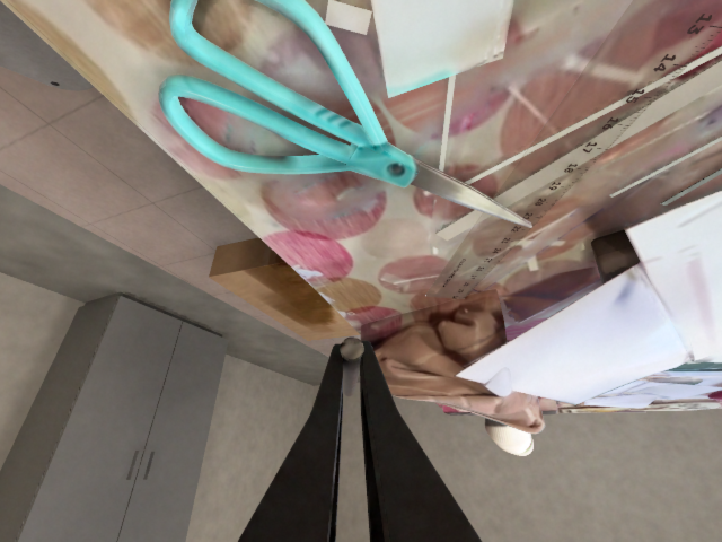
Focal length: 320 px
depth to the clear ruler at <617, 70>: 4.1in
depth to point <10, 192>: 47.5in
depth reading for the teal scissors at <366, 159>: 4.9in
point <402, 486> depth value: 2.7in
